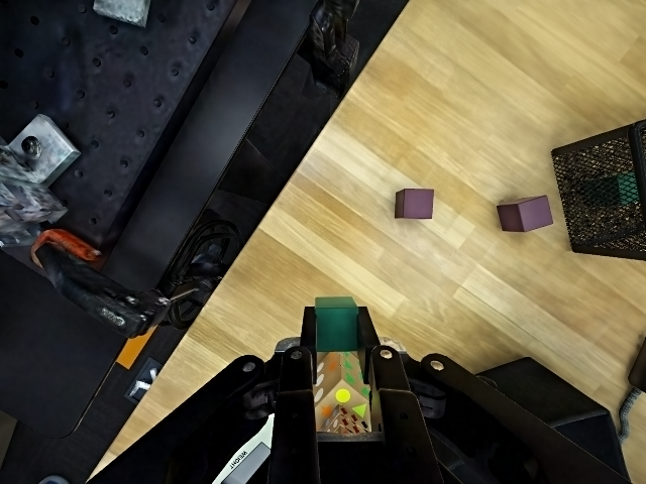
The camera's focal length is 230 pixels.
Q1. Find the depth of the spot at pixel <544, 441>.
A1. 63 millimetres

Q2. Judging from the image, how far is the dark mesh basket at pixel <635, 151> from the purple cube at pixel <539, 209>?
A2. 59 millimetres

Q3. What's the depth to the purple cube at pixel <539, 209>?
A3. 195 millimetres

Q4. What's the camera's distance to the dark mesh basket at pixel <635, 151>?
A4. 158 millimetres

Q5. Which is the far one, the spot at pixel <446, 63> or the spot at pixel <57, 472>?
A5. the spot at pixel <57, 472>

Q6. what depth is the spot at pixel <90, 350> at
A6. 199 millimetres

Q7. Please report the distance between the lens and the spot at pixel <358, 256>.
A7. 228 millimetres

